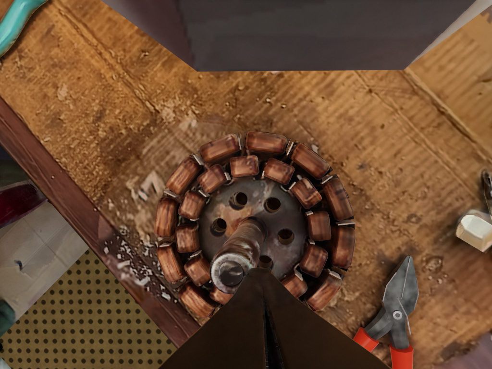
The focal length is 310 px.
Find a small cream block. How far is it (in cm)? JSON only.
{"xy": [474, 230], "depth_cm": 21.7}
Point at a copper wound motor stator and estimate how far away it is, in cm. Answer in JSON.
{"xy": [309, 258], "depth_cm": 18.7}
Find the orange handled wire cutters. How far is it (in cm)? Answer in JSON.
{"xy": [396, 294], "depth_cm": 22.4}
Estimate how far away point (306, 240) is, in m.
0.20
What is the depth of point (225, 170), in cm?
20.3
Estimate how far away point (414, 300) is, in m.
0.22
